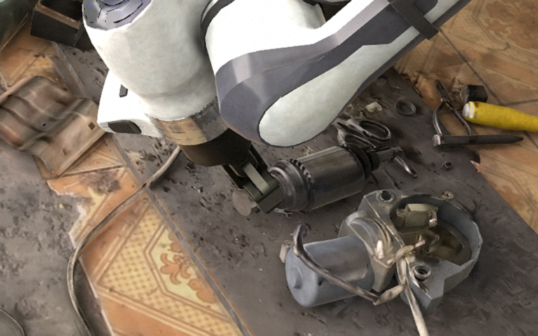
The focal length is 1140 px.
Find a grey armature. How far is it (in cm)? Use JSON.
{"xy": [344, 162], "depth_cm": 120.2}
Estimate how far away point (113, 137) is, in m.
1.24
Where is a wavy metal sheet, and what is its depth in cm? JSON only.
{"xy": [62, 136], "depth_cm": 120.3}
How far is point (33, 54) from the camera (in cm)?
132.0
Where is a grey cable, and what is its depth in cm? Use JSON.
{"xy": [70, 267], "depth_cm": 109.1}
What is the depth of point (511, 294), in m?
1.19
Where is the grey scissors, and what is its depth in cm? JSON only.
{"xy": [342, 132], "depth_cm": 130.9}
